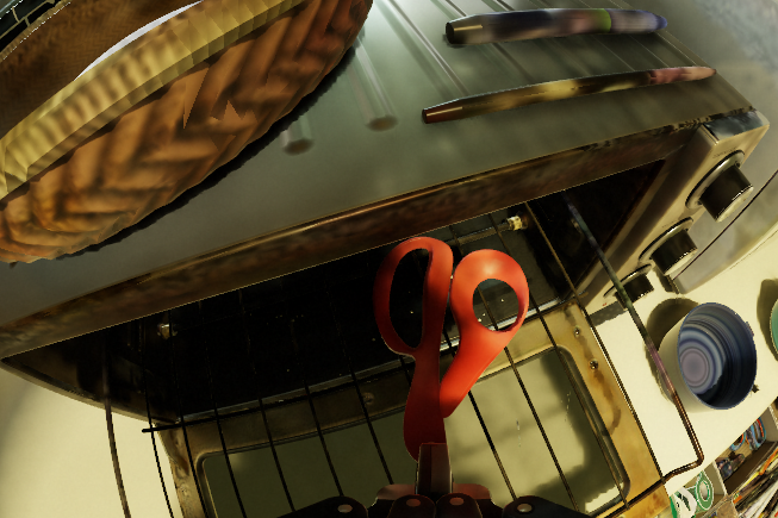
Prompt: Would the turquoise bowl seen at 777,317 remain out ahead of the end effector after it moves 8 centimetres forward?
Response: yes

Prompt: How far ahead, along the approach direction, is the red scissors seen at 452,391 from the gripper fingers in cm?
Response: ~3.9 centimetres

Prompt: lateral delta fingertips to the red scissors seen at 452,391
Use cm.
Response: right 0.8 centimetres

